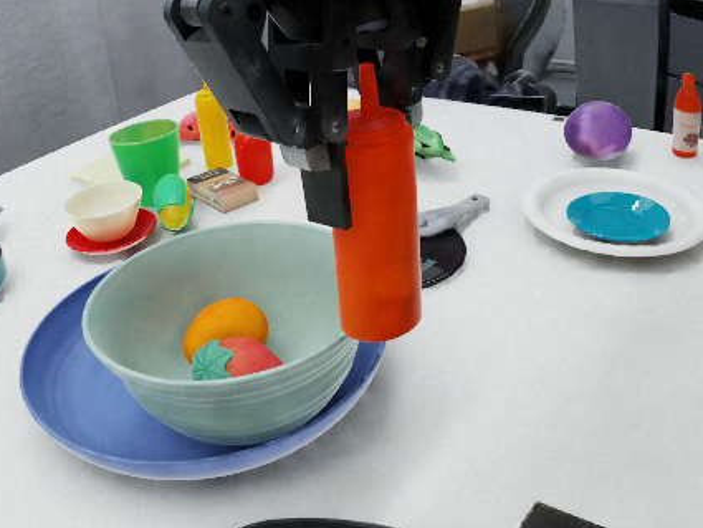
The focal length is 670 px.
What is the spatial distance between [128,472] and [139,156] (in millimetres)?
402

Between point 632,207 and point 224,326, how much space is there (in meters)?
0.412

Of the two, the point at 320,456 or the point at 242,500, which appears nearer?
the point at 242,500

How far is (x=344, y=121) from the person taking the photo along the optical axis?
0.767 feet

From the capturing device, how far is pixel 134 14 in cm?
125.8

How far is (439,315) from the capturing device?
0.495 m

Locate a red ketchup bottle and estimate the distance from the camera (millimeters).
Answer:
(374, 267), 265 millimeters

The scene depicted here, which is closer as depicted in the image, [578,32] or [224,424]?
[224,424]

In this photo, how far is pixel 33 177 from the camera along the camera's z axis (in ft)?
2.690

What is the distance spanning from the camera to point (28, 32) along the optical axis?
104.7cm

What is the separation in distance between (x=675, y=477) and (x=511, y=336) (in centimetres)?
16.1

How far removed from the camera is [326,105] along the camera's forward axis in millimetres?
226

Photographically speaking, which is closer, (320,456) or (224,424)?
(224,424)

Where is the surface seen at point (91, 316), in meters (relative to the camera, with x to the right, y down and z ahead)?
(-0.145, 0.031, 0.357)

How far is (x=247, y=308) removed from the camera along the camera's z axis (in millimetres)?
409

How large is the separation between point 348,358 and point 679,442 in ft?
0.671

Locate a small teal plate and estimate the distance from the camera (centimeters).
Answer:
[593,217], 59.6 centimeters

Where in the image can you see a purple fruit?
(589, 133)

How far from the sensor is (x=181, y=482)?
0.367m

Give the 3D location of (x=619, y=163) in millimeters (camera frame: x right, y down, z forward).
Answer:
(302, -108, 709)
